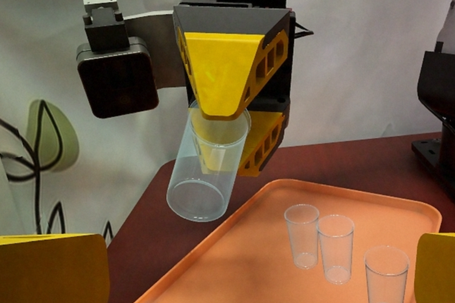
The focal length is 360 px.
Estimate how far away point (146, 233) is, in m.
0.429
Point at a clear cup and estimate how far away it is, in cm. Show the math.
Position in the image: (216, 139)
Endpoints: (193, 220), (219, 120)
Apparent size = √((219 − 193)² + (220 − 120)²) = 103 px
Real size ≈ 4.3 cm
Distance from the camera = focal length × real size / apparent size = 360 × 4.3 / 103 = 15.0 cm
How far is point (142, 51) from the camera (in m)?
0.212
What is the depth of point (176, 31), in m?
0.195
